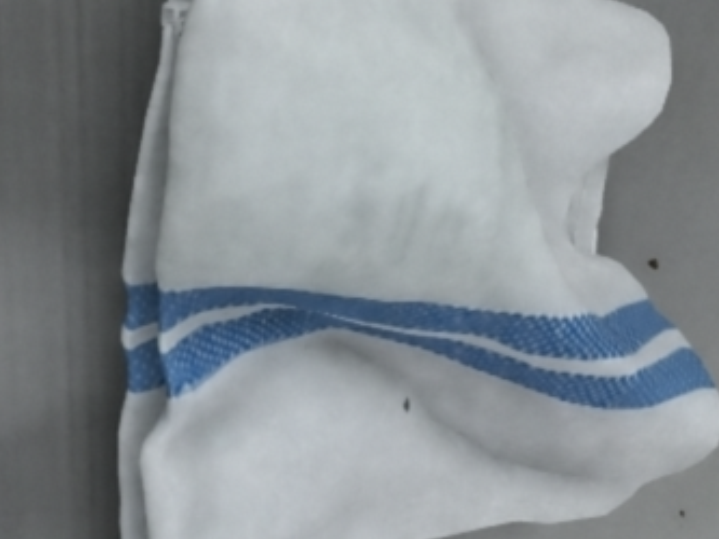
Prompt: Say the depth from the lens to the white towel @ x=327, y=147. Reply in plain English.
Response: The depth of the white towel @ x=327, y=147 is 16.3 centimeters.

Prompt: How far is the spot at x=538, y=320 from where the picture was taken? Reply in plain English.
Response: The distance between the lens and the spot at x=538, y=320 is 20.4 centimeters.

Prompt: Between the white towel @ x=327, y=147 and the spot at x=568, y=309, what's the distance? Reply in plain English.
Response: The direct distance between the white towel @ x=327, y=147 and the spot at x=568, y=309 works out to 7.0 centimeters.

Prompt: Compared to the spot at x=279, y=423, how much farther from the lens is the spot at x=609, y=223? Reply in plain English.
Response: Subtracting the depth of the spot at x=279, y=423 from that of the spot at x=609, y=223 gives 11.6 centimeters.

